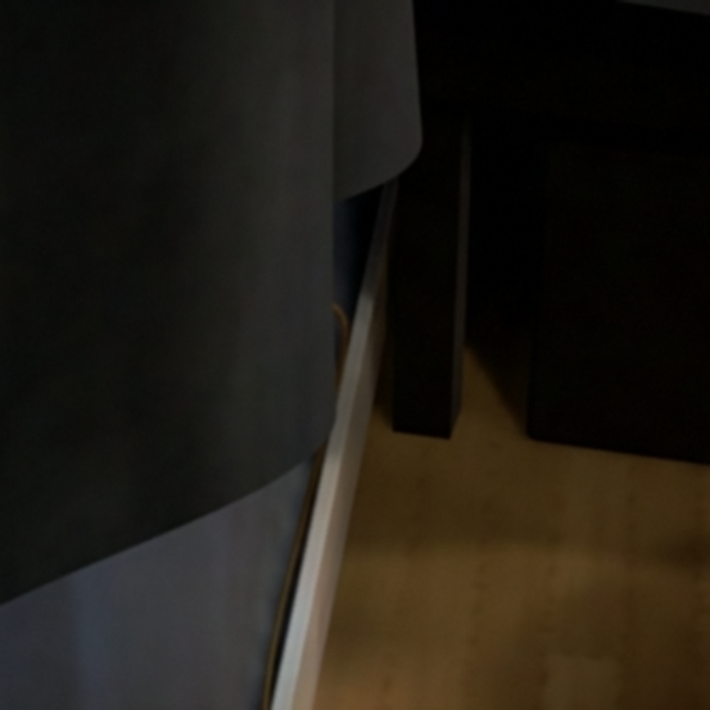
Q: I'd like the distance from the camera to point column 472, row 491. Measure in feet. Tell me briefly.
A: Approximately 7.4 ft.
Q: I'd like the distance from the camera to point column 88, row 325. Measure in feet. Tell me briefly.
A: Approximately 2.3 ft.
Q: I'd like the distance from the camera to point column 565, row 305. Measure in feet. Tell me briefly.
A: Approximately 7.4 ft.
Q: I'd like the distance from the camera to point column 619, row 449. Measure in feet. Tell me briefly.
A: Approximately 7.6 ft.
